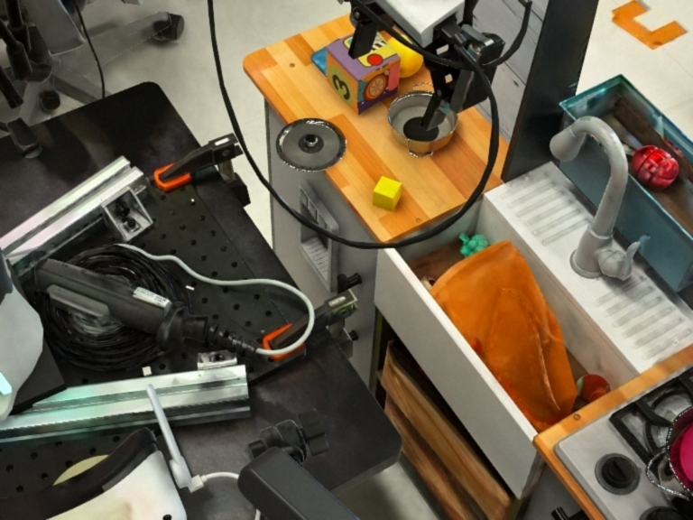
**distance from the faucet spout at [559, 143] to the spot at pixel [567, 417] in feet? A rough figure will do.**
1ft.

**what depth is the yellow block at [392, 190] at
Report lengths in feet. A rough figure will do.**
5ft.

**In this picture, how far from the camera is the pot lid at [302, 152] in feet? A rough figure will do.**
5ft.

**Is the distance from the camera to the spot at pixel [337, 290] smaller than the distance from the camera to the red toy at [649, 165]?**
No.

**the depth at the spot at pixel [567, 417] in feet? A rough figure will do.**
4ft.

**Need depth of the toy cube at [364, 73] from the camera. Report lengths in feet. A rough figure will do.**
5ft.

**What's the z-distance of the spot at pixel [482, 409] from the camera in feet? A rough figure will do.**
4ft.

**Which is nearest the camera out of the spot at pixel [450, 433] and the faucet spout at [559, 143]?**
The faucet spout at [559, 143].

